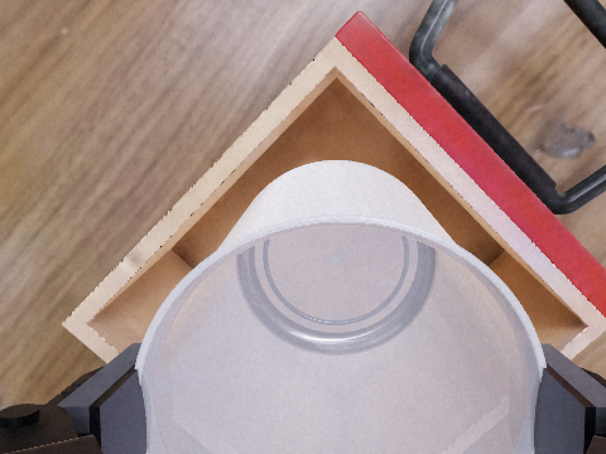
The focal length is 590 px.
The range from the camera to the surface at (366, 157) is 244mm.
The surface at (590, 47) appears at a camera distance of 231mm.
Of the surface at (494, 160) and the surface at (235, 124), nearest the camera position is the surface at (494, 160).
